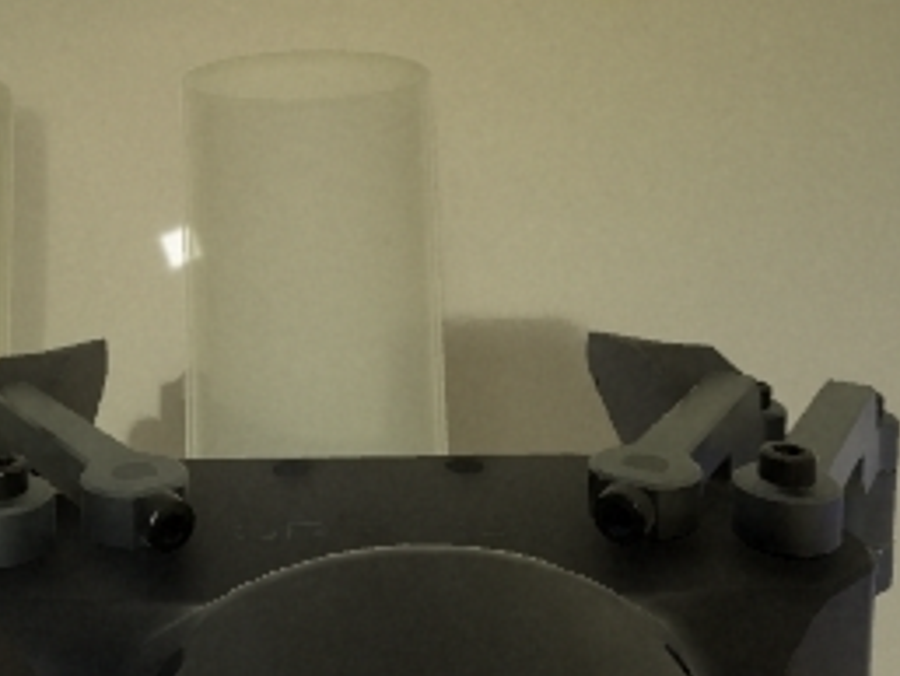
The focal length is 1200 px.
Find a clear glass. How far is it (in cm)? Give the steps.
Pixel: (358, 299)
Opposite edges: (182, 257), (437, 250)
Size in pixels = sqrt((437 - 182)^2 + (257 - 250)^2) = 255 px
Actual size ≈ 5.9 cm
Depth = focal length * actual size / size in pixels = 1200 * 5.9 / 255 = 27.8 cm
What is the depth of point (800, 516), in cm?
11.3
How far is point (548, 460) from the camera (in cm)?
14.0
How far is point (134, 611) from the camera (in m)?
0.106
